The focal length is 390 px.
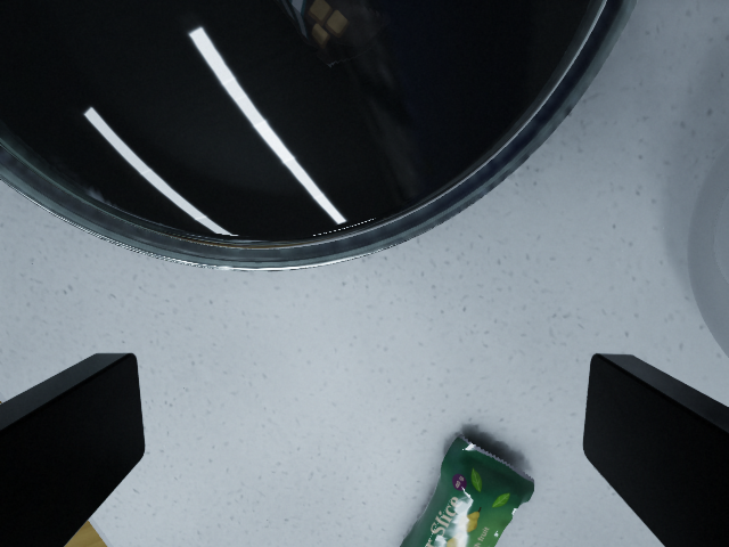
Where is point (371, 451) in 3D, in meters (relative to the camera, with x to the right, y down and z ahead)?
(0.005, 0.109, 0.239)

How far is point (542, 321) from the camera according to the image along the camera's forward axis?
22.1 cm

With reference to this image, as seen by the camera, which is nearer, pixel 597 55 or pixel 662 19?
pixel 597 55

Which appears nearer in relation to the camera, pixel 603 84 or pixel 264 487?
pixel 603 84

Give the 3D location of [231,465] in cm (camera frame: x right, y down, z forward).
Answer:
(-8.2, 11.9, 24.1)

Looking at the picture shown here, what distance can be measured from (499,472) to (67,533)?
0.719ft

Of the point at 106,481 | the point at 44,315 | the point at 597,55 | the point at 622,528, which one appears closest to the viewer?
the point at 106,481

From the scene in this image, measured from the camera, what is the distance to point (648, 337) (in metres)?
0.223

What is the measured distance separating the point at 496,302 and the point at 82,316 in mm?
234

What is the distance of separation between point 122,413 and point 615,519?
301mm

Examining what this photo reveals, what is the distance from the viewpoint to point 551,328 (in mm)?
222

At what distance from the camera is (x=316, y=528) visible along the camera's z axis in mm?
250

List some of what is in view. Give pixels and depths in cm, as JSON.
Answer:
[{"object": "green snack bar", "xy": [482, 484], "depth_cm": 21.8}]

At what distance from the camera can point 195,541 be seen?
253 mm

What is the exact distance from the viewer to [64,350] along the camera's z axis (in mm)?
226

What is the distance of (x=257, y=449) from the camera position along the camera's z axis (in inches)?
9.40

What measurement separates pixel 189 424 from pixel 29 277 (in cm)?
12.2

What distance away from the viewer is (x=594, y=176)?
0.205m
